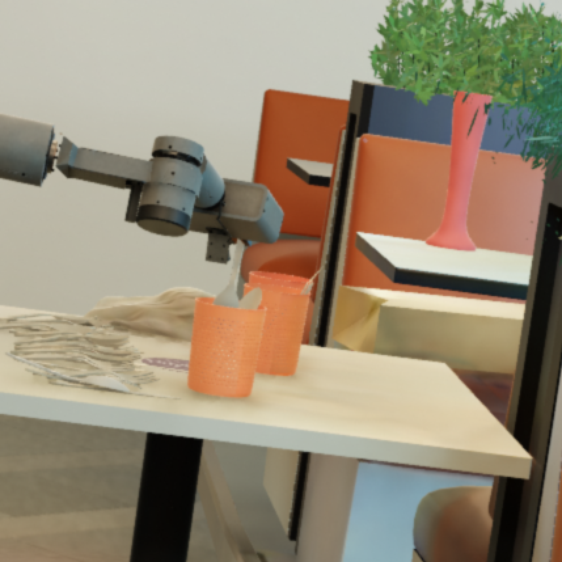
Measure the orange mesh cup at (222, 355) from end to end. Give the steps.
Actual size ~ 10.9 cm
Endpoints: (216, 395), (230, 307)
Apparent size = sqrt((230 - 216)**2 + (395 - 307)**2) = 89 px
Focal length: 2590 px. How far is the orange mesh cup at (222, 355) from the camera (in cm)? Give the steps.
Distance from the camera = focal length * actual size / apparent size = 2590 * 10.9 / 89 = 317.2 cm
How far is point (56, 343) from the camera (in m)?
3.350
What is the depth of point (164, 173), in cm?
287.0
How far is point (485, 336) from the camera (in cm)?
490.6
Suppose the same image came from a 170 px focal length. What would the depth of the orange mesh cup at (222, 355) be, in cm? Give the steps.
Distance from the camera = focal length * actual size / apparent size = 170 * 10.9 / 89 = 20.8 cm
